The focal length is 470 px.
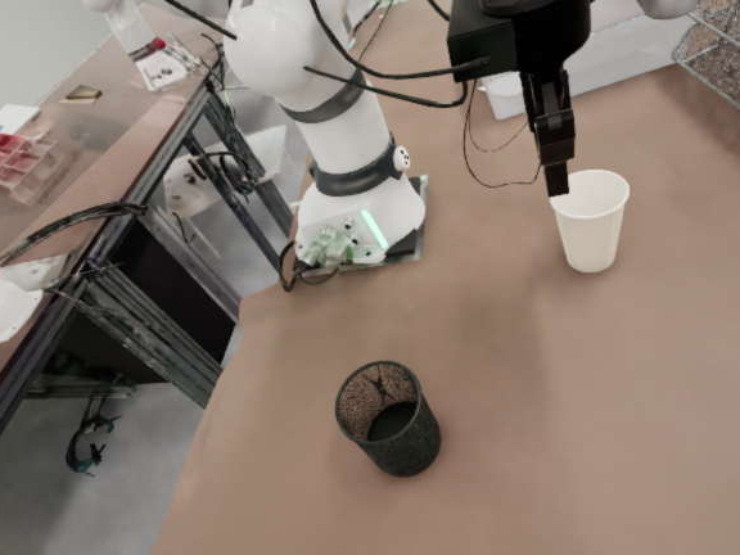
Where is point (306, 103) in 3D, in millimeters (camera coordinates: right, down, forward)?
(-74, -200, 541)

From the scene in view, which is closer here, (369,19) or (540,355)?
(540,355)

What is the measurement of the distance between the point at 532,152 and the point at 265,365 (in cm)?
53.7

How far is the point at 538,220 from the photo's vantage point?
677 mm

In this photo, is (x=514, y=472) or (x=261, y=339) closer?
(x=514, y=472)

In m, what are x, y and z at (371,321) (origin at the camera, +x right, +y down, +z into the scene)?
(0.002, 0.062, 0.660)

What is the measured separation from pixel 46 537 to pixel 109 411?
44.6 centimetres

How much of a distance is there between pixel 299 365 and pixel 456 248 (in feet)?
0.919

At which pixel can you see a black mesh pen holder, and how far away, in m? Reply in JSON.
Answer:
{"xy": [388, 434], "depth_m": 0.539}

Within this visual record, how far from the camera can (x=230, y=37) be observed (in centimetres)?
45.2

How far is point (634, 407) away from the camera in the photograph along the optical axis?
475 mm

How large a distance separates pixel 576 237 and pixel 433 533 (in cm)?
35.1

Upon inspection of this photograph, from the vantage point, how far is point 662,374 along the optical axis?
48.7 centimetres

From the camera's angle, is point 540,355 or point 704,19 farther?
point 704,19

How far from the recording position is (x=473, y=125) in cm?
88.4

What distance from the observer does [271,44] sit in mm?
447

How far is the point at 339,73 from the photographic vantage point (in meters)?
0.528

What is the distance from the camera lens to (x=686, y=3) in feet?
0.998
